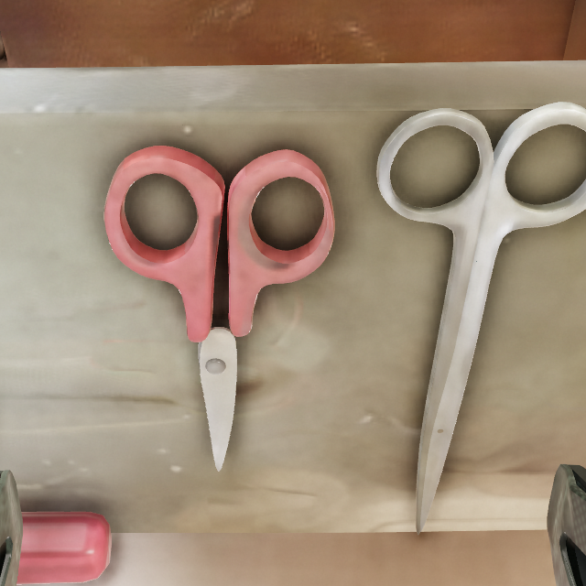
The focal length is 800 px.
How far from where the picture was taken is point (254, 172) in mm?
204

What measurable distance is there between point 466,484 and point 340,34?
41.0 cm

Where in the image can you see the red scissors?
(186,272)

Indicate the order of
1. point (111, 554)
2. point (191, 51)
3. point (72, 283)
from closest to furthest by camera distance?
point (72, 283)
point (111, 554)
point (191, 51)

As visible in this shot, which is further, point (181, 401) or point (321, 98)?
point (181, 401)

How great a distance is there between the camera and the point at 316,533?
317mm

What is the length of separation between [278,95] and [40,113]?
6.1 centimetres

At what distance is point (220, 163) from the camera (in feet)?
0.690

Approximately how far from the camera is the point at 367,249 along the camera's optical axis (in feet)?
0.753

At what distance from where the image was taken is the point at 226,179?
0.700 feet

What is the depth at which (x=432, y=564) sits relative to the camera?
0.307 metres

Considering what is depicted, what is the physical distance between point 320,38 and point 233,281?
42.9 centimetres

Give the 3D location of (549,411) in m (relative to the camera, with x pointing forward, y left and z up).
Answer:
(0.275, -0.088, -0.041)

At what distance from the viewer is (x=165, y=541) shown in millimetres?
312

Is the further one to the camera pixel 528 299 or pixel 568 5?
pixel 568 5

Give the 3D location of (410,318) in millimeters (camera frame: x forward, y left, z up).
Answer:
(246, -36, -8)

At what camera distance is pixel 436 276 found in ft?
0.776

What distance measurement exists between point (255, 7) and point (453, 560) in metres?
0.442
